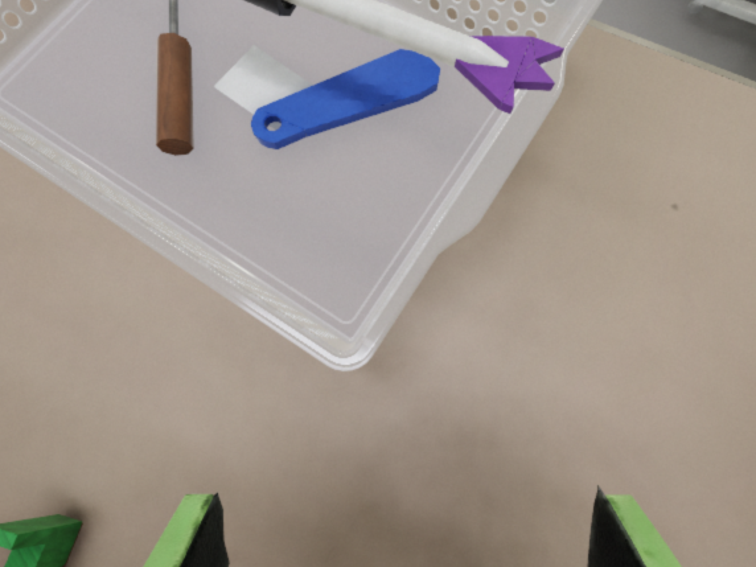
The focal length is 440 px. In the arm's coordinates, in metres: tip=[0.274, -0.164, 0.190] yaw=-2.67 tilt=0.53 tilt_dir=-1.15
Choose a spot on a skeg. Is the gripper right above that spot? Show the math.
Skeg: at (390, 86)
Where the gripper would land: (392, 432)
Error right in the picture ≈ -0.002 m
Error up in the picture ≈ 0.188 m
Picture right, in the arm's axes = (cos(yaw), sin(yaw)) = (cos(-2.67), sin(-2.67)) = (-0.891, -0.454)
Picture up, in the arm's axes = (-sin(yaw), cos(yaw)) = (0.454, -0.891)
Move = error right × picture right + error up × picture up = -0.002 × (-0.891, -0.454) + 0.188 × (0.454, -0.891) = (0.087, -0.167) m
Target = tip + move = (0.274, -0.164) + (0.087, -0.167) = (0.361, -0.331) m
Distance to move = √(0.087² + (-0.167)²) = 0.188 m
Lined up (within 0.02 m)? 0.188 ≥ 0.02, so no
